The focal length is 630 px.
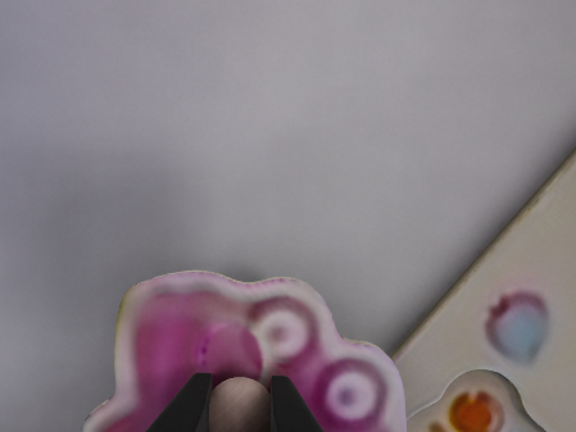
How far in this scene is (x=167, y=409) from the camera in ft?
0.296

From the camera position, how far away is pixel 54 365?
16.7cm

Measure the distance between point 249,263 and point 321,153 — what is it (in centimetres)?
3.5

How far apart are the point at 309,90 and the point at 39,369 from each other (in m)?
0.105

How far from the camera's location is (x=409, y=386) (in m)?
0.163

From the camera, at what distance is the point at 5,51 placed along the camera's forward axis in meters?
0.165

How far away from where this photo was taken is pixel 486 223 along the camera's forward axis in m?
0.170

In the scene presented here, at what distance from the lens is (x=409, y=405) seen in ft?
0.537

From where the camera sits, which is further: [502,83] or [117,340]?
[502,83]

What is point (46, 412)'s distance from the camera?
0.548 ft

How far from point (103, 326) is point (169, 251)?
2.7 cm

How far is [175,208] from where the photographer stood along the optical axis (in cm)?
16.7

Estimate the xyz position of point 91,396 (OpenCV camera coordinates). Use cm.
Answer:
(-5.3, 4.9, 16.7)

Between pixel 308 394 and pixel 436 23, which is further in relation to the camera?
pixel 436 23

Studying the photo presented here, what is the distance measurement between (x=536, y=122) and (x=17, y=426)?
0.162m

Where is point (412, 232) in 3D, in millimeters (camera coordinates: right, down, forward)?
(33, 4, 170)

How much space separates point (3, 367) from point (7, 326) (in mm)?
11

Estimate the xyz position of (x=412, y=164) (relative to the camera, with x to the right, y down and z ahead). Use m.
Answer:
(0.033, -0.014, 0.169)

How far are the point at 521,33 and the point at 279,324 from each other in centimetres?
10.7

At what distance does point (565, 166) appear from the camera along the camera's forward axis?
0.165 m

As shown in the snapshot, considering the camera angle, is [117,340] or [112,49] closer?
[117,340]
